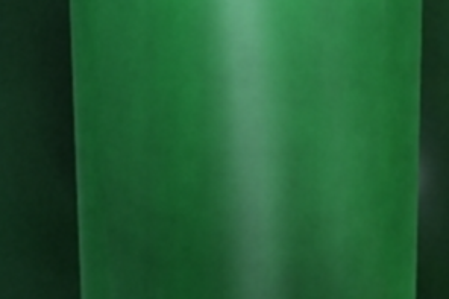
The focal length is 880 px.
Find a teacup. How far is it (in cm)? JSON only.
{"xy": [199, 116], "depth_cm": 10.0}
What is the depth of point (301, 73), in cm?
10.0
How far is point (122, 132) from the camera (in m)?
0.10
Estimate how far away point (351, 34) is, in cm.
10.3
